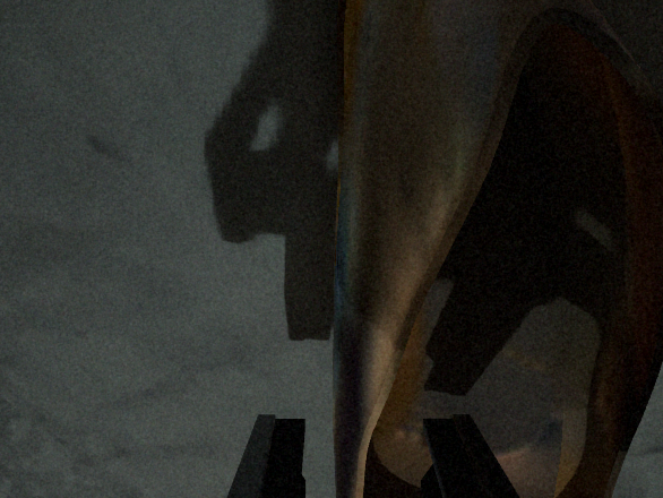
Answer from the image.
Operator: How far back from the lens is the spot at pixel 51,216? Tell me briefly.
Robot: Maybe 18.1 centimetres.
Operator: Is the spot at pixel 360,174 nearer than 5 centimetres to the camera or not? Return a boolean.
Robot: false
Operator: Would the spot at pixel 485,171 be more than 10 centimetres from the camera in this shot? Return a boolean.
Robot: false
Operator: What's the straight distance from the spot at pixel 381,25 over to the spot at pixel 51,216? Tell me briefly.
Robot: approx 12.1 centimetres
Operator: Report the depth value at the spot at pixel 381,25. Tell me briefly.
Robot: 10.3 centimetres.
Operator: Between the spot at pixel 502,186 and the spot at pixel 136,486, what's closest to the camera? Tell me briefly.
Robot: Looks like the spot at pixel 502,186.
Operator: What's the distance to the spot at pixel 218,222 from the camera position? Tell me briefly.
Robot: 17.6 centimetres.
